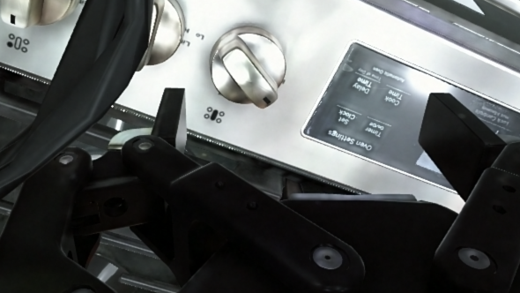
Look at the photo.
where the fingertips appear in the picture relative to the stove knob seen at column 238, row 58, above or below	below
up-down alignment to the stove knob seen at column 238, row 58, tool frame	down 1.6 centimeters
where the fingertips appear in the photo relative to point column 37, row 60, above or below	below
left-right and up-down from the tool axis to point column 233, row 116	left 2.3 centimeters, down 7.3 centimeters
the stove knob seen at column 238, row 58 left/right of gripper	left
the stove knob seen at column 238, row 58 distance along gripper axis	9.0 centimeters
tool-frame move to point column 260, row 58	left 0.6 centimeters, down 2.2 centimeters, forward 10.7 centimeters
